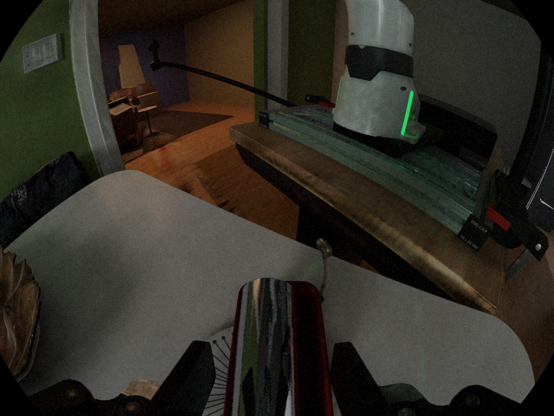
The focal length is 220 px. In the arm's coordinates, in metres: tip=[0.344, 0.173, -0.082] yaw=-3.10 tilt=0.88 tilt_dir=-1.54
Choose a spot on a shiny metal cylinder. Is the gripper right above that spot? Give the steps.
Shiny metal cylinder: pixel (270, 299)
Going straight down, the gripper lands at: (272, 360)
Error right in the picture ≈ -0.002 m
Error up in the picture ≈ 0.033 m
Picture right, in the arm's axes = (cos(yaw), sin(yaw)) = (cos(-3.10), sin(-3.10)) = (-0.999, -0.042)
Picture up, in the arm's axes = (-sin(yaw), cos(yaw)) = (0.042, -0.999)
Move = error right × picture right + error up × picture up = -0.002 × (-0.999, -0.042) + 0.033 × (0.042, -0.999) = (0.003, -0.033) m
New position = tip + move = (0.344, 0.173) + (0.003, -0.033) = (0.347, 0.140) m
Distance to move = √(0.003² + (-0.033)²) = 0.033 m
Lined up (within 0.02 m)? 0.033 ≥ 0.02, so no
